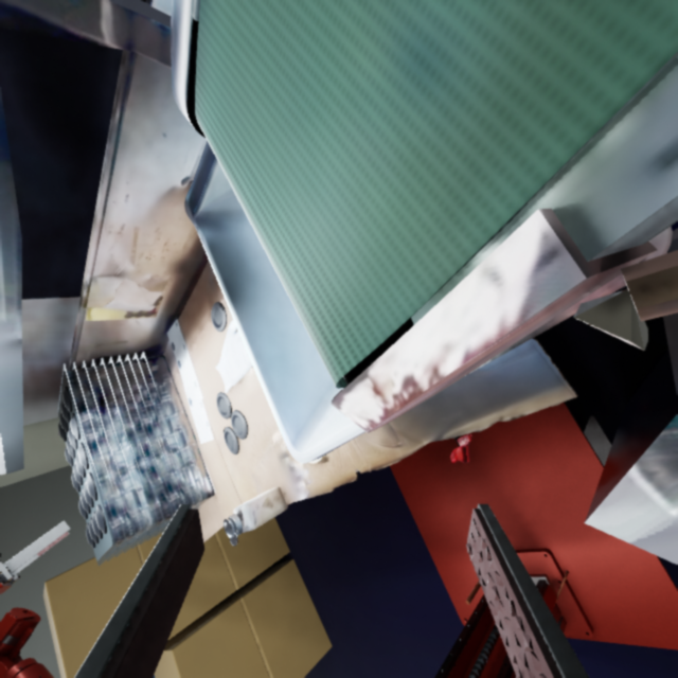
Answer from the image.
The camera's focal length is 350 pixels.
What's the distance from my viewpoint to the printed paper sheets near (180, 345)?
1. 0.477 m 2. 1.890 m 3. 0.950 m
3

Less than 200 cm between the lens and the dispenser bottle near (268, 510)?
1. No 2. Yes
2

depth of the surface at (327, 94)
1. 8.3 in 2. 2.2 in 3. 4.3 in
1

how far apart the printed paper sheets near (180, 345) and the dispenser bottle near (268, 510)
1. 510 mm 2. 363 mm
1

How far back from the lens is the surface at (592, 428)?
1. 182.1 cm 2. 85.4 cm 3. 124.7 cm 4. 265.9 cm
2

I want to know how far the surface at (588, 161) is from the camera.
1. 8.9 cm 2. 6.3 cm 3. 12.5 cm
3

